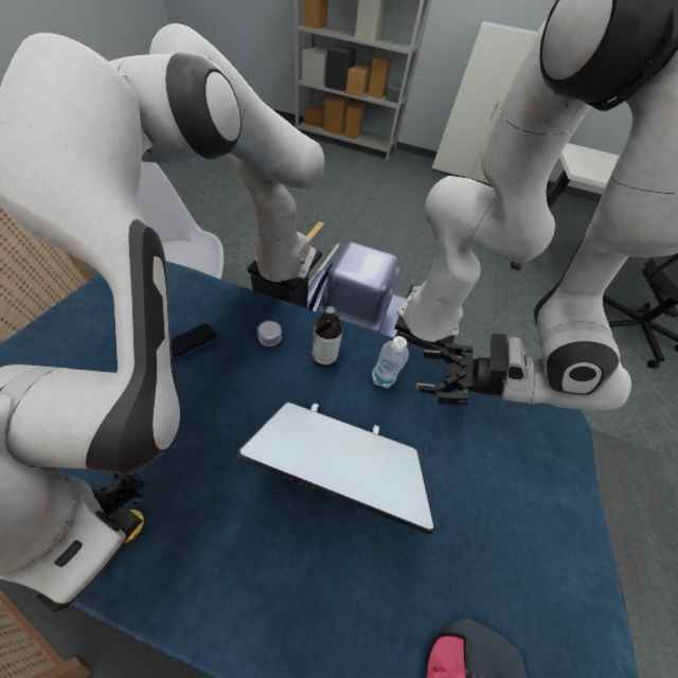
Does the bottle at (x=322, y=345) fit in 14 cm of space side to side? (yes/no)
Answer:
yes
Which sits further from the lens, the black eraser at (x=196, y=343) or the whiteboard at (x=370, y=468)?
Answer:
black eraser
How far away does the clear water bottle at (x=382, y=373) sit from the point where this was shot? Answer in cm.
Answer:
65.2
